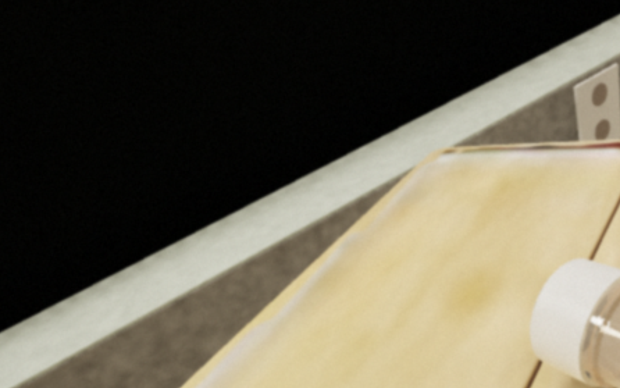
Not the pixel distance, the real one: how far is the surface at (x=182, y=257) from the surface at (x=363, y=269) in inches?
Answer:
9.2 in.
Is the surface at (x=230, y=70) less than 10 in from the camera? Write 1 for yes and 0 for no.
Answer:
0
For this photo, is the surface at (x=344, y=173) or the surface at (x=495, y=242) closer to the camera?
Answer:
The surface at (x=495, y=242).
In this picture, how far from the camera is the surface at (x=182, y=257) in inches?
Answer:
18.5 in.
Which sits closer to the camera, the surface at (x=225, y=177) or the surface at (x=363, y=269), in this frame?
Answer:
The surface at (x=363, y=269).
How far from the camera would you say the surface at (x=530, y=95) is in inches?
Answer:
21.3 in.
